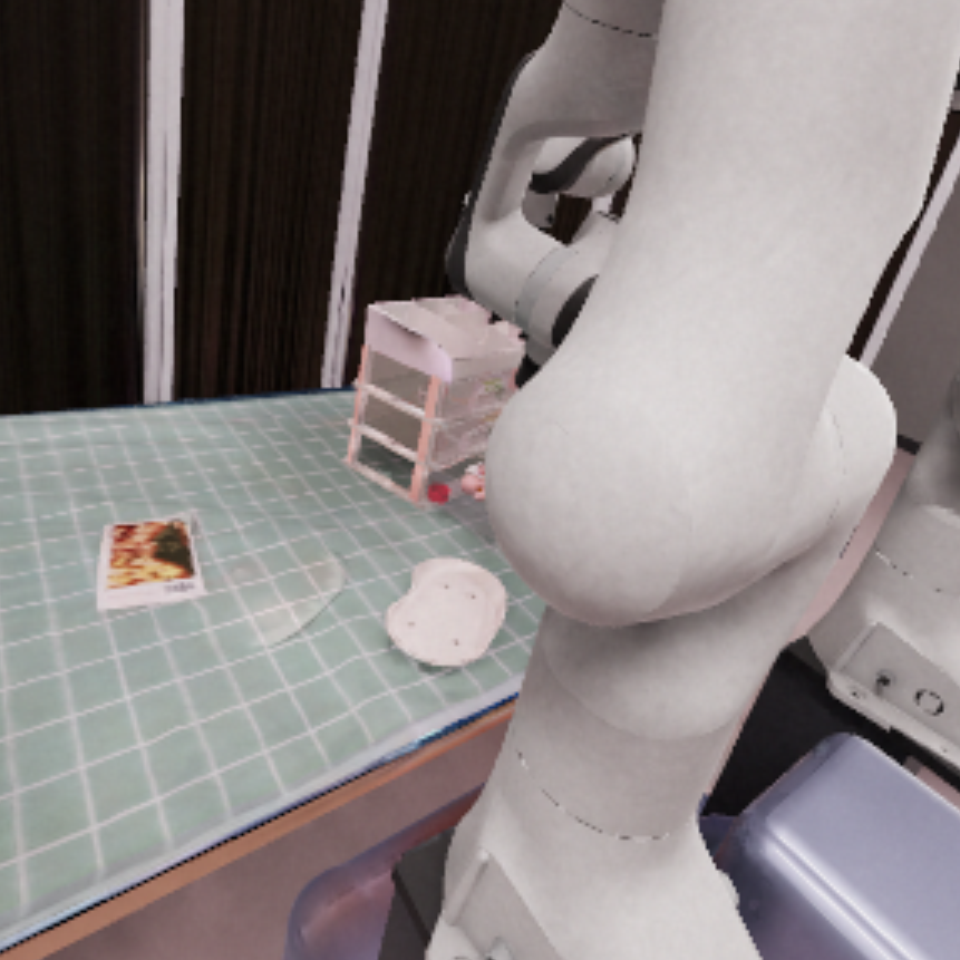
Does a 18 centimetres opening suffice to grasp the white tray across its width? Answer yes or no.
Answer: yes
Roughly how far is the picture card near [135, 546] from the white tray near [439, 627] in the actual scene in centimetres? No need to be exact. Write numbers in words.
Answer: thirty-three centimetres
